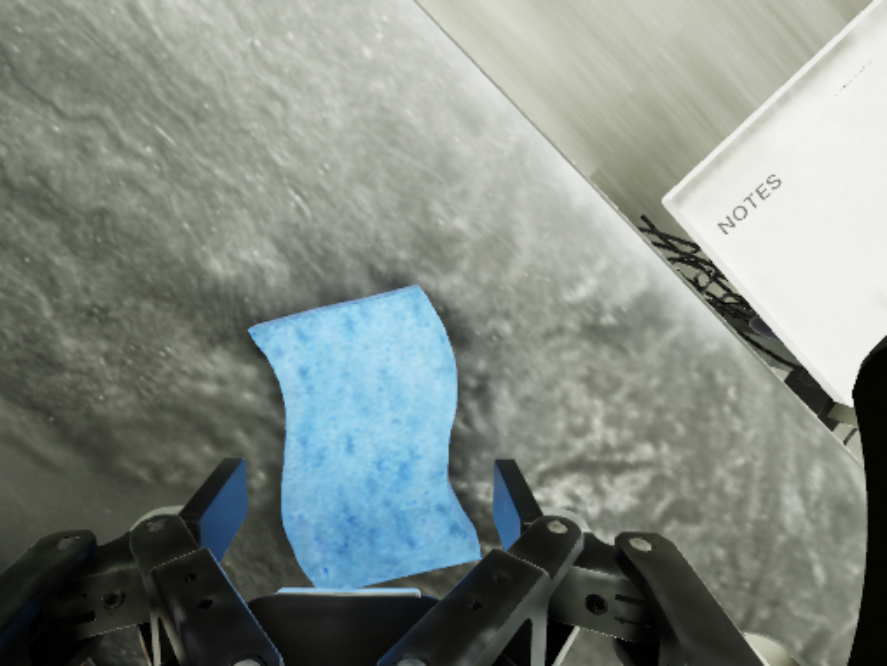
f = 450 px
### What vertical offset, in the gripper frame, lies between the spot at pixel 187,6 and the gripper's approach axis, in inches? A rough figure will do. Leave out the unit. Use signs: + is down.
-7

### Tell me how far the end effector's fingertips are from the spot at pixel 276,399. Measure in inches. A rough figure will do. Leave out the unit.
2

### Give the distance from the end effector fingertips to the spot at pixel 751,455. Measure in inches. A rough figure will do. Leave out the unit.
7

